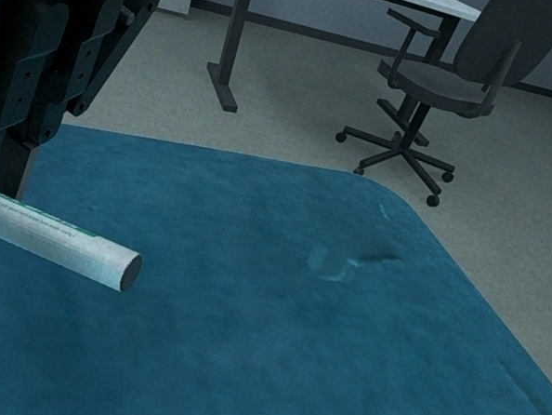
In camera coordinates, the white marker near <76, 248> has a depth of 0.172 m.
The actual distance between the white marker near <76, 248> and point <326, 299> is close to 0.182 m.
Point <191, 409> and point <268, 290> differ in depth, and the closer of them is point <191, 409>.
